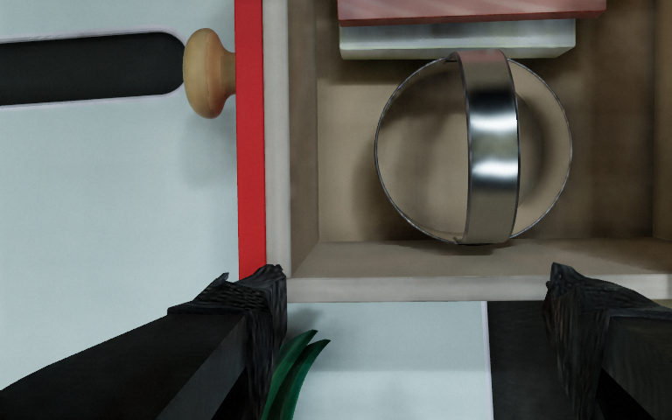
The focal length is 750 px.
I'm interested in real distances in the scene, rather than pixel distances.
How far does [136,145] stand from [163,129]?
0.42 inches

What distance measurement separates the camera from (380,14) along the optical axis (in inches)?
8.31

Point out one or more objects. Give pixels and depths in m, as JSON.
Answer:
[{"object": "round metal cookie cutter", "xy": [488, 67], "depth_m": 0.181}]

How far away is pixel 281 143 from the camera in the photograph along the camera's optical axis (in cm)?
16.6

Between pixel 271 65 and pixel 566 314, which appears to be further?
pixel 271 65

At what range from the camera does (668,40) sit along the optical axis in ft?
0.756

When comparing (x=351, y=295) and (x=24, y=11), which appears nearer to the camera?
(x=351, y=295)

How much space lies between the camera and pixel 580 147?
0.244 m

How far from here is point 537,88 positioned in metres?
0.219

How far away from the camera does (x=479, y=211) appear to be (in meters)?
0.179

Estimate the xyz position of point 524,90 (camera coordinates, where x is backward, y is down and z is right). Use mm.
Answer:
(-233, -37, 59)

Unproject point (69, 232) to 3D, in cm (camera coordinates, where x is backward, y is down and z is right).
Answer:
(-26.2, 0.8, -9.4)

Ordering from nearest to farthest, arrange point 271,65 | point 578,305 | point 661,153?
point 578,305 < point 271,65 < point 661,153

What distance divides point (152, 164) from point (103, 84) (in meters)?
0.034

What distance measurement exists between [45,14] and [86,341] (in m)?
0.115

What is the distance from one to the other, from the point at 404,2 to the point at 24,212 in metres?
0.151

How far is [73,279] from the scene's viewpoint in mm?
263

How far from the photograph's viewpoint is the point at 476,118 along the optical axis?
173 mm
